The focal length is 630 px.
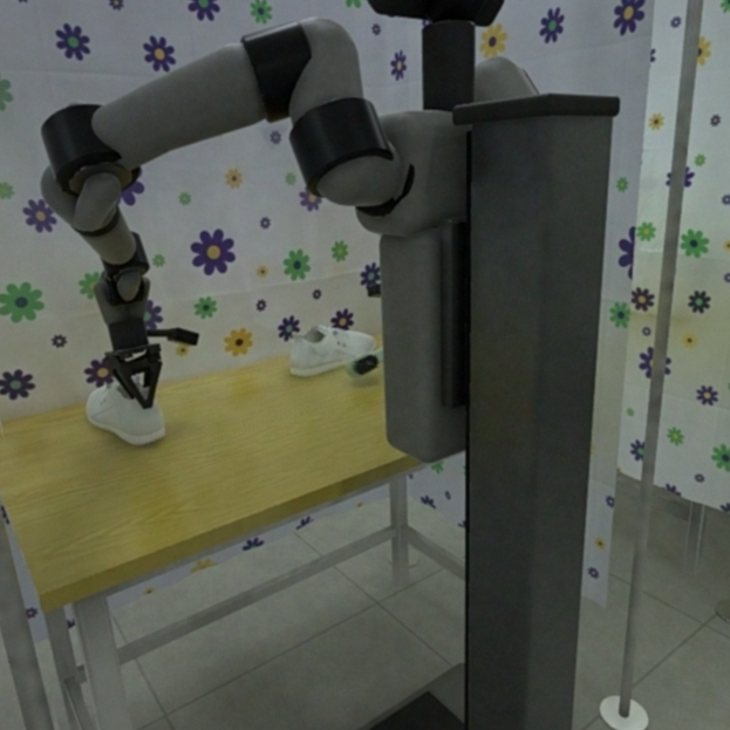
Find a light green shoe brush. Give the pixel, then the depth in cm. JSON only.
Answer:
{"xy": [360, 369], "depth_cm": 125.9}

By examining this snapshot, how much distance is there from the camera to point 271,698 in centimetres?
146.6

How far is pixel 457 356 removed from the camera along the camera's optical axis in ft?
2.405

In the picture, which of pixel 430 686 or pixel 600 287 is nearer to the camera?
pixel 600 287

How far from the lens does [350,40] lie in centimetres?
65.2

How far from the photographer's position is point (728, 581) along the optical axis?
5.861 ft

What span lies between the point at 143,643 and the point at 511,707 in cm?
90.8

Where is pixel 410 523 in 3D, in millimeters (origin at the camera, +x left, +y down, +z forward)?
(-155, 535, 2147)

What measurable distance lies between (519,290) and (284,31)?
35.0 centimetres

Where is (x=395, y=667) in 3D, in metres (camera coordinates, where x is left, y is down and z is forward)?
(-0.074, 0.732, 1.540)

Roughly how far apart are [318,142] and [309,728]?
1.268m

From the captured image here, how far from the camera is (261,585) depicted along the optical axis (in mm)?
1553

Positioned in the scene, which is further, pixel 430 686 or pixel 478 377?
pixel 430 686

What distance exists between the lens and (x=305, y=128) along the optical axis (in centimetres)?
62.5

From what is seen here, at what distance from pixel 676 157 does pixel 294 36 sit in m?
0.694

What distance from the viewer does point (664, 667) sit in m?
1.503

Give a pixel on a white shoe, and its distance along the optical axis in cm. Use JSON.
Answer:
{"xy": [327, 348], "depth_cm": 137.7}

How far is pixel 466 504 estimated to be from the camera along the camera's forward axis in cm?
78.8

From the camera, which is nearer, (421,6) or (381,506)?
(421,6)
